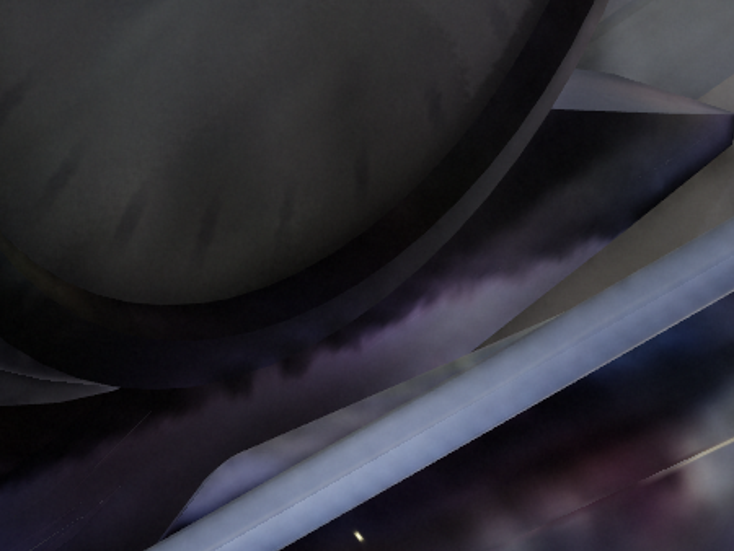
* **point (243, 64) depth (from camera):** 44 cm.
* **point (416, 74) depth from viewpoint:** 47 cm.
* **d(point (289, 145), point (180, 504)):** 6 cm.
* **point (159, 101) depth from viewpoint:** 43 cm.
